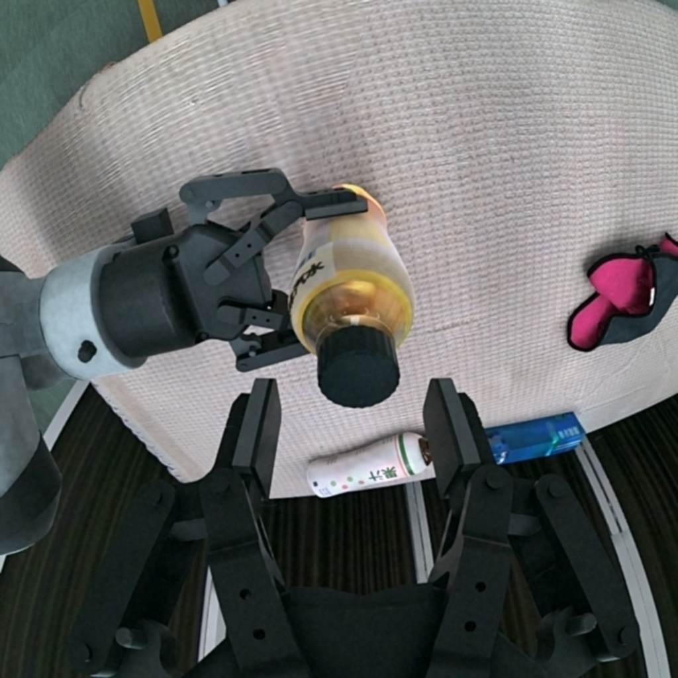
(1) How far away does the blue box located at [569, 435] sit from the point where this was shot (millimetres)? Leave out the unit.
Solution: 425
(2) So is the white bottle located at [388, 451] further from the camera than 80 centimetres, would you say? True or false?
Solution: false
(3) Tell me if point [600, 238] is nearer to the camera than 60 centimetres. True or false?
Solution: true
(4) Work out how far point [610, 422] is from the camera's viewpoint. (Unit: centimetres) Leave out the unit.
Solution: 49.4
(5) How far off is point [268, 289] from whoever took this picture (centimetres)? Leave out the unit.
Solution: 20.1
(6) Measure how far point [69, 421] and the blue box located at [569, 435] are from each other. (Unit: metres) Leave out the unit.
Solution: 1.026
